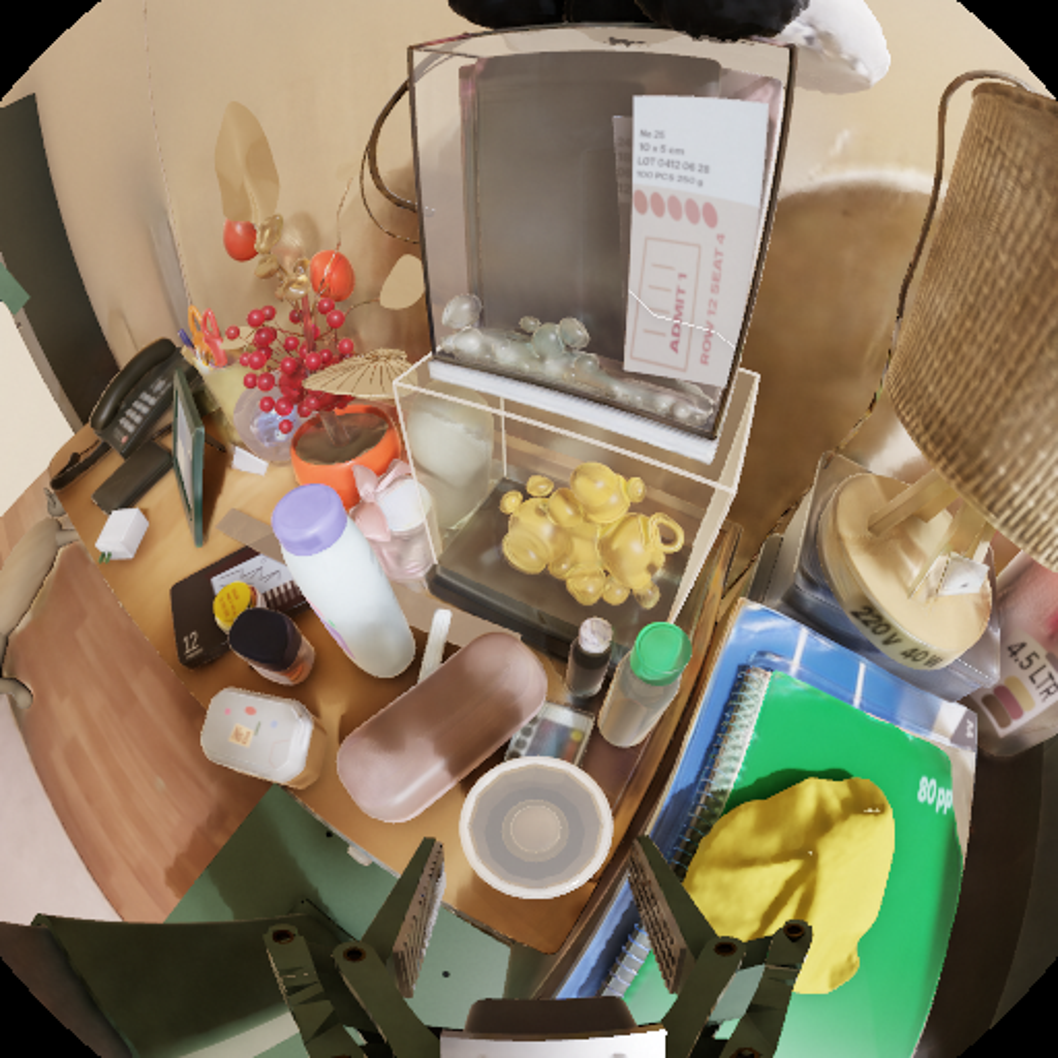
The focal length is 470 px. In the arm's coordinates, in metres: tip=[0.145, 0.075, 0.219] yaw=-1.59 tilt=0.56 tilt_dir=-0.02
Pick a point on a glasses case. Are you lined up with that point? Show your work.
Glasses case: at (443, 736)
Spot straight below the gripper: (533, 856)
Gap right in the image ≈ -0.057 m
Gap up in the image ≈ 0.075 m
Image right, in the arm's axes = (cos(yaw), sin(yaw)) = (cos(-1.59), sin(-1.59)) = (-0.019, -1.000)
Image up, in the arm's axes = (-sin(yaw), cos(yaw)) = (1.000, -0.019)
Move = gap right * image right + gap up * image up = -0.057 * (-0.019, -1.000) + 0.075 * (1.000, -0.019) = (0.076, 0.056) m
Goal = tip + move = (0.145, 0.075) + (0.076, 0.056) = (0.221, 0.131) m
Distance to move = sqrt(0.076^2 + 0.056^2) = 0.094 m
Lined up (within 0.02 m)? 0.094 >= 0.02, so no
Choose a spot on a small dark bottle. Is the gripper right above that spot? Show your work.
Small dark bottle: at (594, 668)
Spot straight below the gripper: (533, 856)
Gap right in the image ≈ 0.038 m
Gap up in the image ≈ 0.117 m
Image right, in the arm's axes = (cos(yaw), sin(yaw)) = (cos(-1.59), sin(-1.59)) = (-0.019, -1.000)
Image up, in the arm's axes = (-sin(yaw), cos(yaw)) = (1.000, -0.019)
Move = gap right * image right + gap up * image up = 0.038 * (-0.019, -1.000) + 0.117 * (1.000, -0.019) = (0.116, -0.040) m
Goal = tip + move = (0.145, 0.075) + (0.116, -0.040) = (0.261, 0.035) m
Distance to move = sqrt(0.116^2 + (-0.040)^2) = 0.123 m
Lined up (within 0.02 m)? 0.123 >= 0.02, so no
